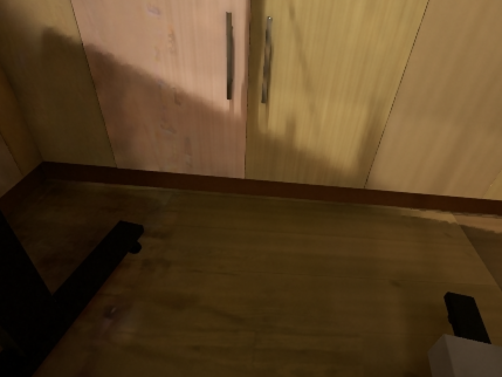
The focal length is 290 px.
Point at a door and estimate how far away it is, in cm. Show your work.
Pixel: (178, 61)
Edges: (81, 38), (249, 44)
Span in the image = sqrt((249 - 81)**2 + (44 - 38)**2) = 168 px
Actual span ~ 40.2 cm
Depth = focal length * actual span / span in the image = 290 * 40.2 / 168 = 69.4 cm
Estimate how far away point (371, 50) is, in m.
0.731
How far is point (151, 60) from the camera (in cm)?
73.4
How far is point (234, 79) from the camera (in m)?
0.766
